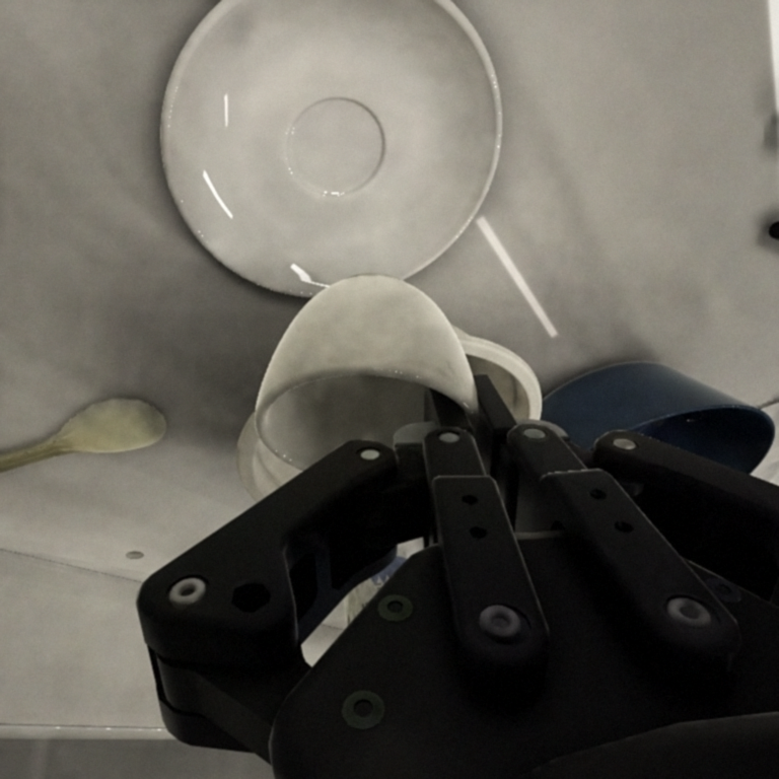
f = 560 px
To point right at the cream spoon at <145, 424>, the image-frame shift for the gripper is down.
From the hand's current position, the cream spoon at <145, 424> is to the left.
Measured from the camera, the cream spoon at <145, 424> is 11.8 inches away.
